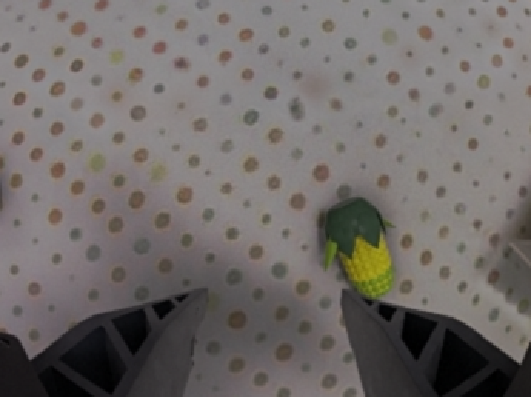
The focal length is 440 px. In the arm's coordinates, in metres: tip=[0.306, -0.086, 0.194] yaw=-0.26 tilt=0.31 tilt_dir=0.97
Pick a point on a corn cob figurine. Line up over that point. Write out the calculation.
Corn cob figurine: at (371, 266)
Spot straight below the gripper: (253, 260)
Offset right in the picture ≈ 0.053 m
Offset up in the picture ≈ -0.001 m
Picture right, in the arm's axes = (cos(yaw), sin(yaw)) = (cos(-0.26), sin(-0.26)) = (0.966, -0.257)
Picture up, in the arm's axes = (-sin(yaw), cos(yaw)) = (0.257, 0.966)
Move = offset right × picture right + offset up × picture up = 0.053 × (0.966, -0.257) + (-0.001) × (0.257, 0.966) = (0.051, -0.015) m
Target = tip + move = (0.306, -0.086) + (0.051, -0.015) = (0.357, -0.101) m
Distance to move = √(0.051² + (-0.015)²) = 0.053 m
Already lined up (within 0.02 m)? 0.053 ≥ 0.02, so no
